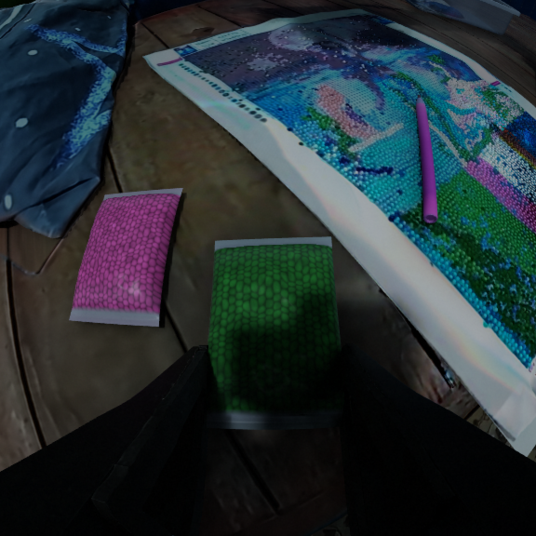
[request] From this photo, how wide is the green bead packet at pixel [261, 281] in inches?
[reply] 1.6
[request] Which of the purple pen and the green bead packet at pixel [261, 281] is the camera farther from?
[reply] purple pen
